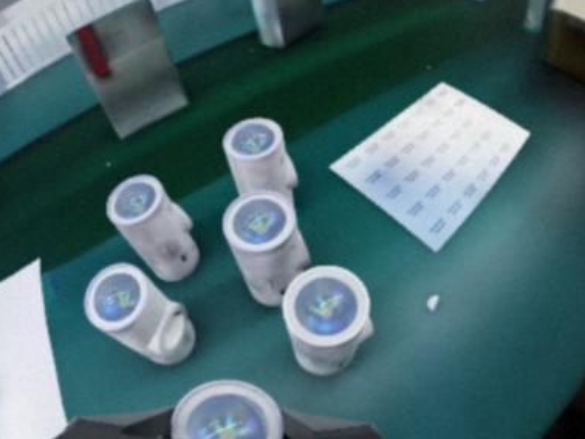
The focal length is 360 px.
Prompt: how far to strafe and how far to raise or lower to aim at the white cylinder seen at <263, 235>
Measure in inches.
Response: right 0.8 inches and up 3.6 inches

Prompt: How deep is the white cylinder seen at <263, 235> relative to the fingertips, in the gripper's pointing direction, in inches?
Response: roughly 2.2 inches

